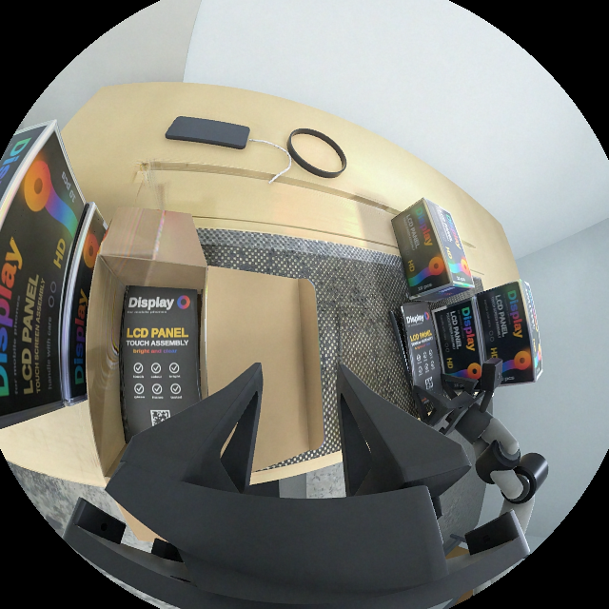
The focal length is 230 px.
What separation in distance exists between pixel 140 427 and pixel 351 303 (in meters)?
0.328

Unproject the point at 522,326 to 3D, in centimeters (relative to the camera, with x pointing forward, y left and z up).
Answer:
(26.3, -36.2, -3.7)

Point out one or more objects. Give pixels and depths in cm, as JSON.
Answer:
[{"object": "dark grey smartphone", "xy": [234, 140], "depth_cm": 33.6}, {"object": "black band", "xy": [343, 166], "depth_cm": 43.1}, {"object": "packet", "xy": [418, 364], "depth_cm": 36.3}, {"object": "box", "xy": [517, 315], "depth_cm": 27.5}]

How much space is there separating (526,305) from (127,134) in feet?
2.527

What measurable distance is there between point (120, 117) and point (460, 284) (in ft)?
2.429

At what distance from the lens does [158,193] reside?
273 mm

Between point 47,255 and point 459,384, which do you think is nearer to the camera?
point 47,255

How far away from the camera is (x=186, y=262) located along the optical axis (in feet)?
0.555

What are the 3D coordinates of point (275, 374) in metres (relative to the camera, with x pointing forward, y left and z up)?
(0.198, 0.026, -0.062)

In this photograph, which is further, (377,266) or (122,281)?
(377,266)

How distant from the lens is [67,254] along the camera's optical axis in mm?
116

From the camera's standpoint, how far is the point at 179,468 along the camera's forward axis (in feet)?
0.114

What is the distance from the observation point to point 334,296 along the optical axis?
0.343m

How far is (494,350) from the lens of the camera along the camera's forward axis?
0.314 metres

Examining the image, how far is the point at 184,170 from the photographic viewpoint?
1.000ft

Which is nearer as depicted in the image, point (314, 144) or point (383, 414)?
point (383, 414)

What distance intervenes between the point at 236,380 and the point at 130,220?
0.527 ft

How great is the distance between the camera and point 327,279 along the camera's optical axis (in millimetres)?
346
